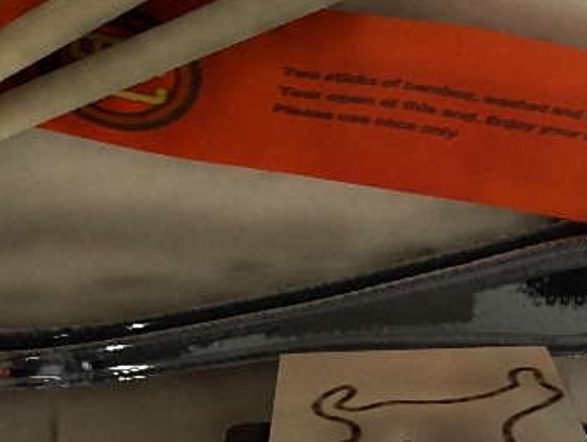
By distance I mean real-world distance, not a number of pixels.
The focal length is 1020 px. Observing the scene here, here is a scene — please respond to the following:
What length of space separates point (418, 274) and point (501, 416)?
5.7 cm

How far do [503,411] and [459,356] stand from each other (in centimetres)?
1.3

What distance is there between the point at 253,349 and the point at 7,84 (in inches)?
2.00

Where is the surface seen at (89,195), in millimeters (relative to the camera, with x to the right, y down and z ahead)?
(-30, -4, 157)

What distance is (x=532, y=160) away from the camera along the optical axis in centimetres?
13.9

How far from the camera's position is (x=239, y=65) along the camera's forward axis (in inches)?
5.07

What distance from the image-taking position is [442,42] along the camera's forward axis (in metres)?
0.128

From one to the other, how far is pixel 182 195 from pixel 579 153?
5.9 cm

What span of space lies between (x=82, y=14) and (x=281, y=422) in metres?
0.049

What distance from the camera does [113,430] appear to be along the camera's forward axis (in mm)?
168

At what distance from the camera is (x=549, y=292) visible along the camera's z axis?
0.148 m

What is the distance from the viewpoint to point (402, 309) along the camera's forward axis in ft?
0.493

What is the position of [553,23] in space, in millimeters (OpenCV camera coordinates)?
(34, -26, 132)

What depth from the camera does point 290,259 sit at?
0.162m

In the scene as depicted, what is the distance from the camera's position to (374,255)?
6.32 inches

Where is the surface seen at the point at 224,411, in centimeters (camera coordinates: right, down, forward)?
(-1.1, 3.0, 16.4)

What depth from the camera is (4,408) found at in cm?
17.4

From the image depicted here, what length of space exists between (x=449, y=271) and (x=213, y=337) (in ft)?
0.117
